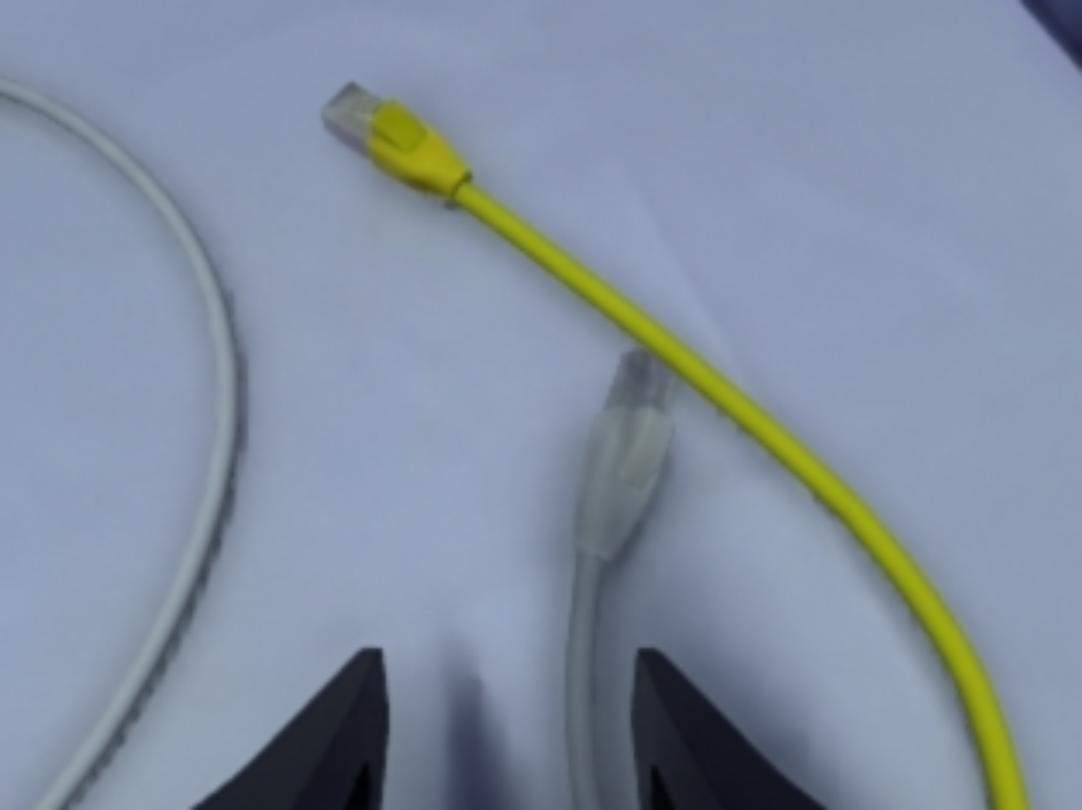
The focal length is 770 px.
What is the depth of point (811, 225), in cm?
18.0
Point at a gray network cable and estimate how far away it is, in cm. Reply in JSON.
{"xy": [580, 773], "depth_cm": 13.5}
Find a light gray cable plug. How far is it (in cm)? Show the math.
Pixel: (615, 453)
Endpoints: (590, 554), (655, 358)
Apparent span = √((655 - 590)² + (554 - 358)²) = 206 px
Real span ≈ 4.3 cm
Depth = focal length × real span / apparent span = 770 × 4.3 / 206 = 16.1 cm
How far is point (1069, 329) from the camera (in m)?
0.170
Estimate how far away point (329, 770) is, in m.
0.076
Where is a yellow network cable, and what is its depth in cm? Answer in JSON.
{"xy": [477, 205], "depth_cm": 17.7}
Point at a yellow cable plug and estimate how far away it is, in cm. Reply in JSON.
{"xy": [387, 125], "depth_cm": 17.3}
